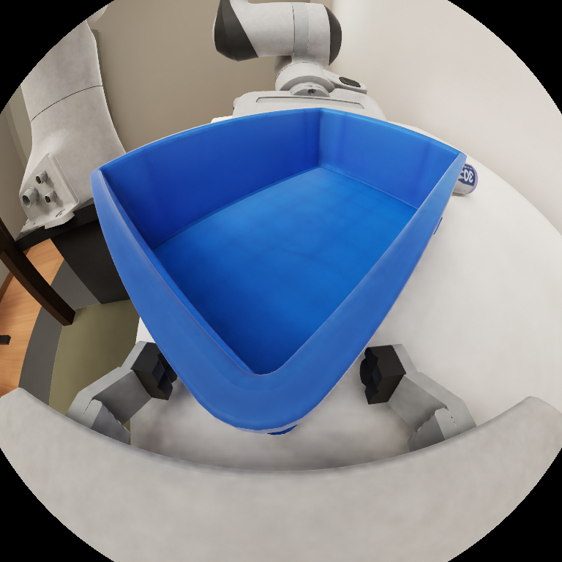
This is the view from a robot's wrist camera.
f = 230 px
The surface at 263,50 lies at roughly 0.193 metres from the camera.
The blue container at 261,215 lies at roughly 0.169 metres from the camera.
The surface at 154,492 lies at roughly 0.025 metres from the camera.
The surface at 508,324 lies at roughly 0.104 metres from the camera.
The surface at 437,385 lies at roughly 0.057 metres from the camera.
The surface at 191,427 lies at roughly 0.079 metres from the camera.
Comparing the surface at 307,432 and the surface at 320,38, the smaller distance from the camera belongs to the surface at 307,432.
The blue container at 261,215 and the surface at 437,385 are 0.156 metres apart.
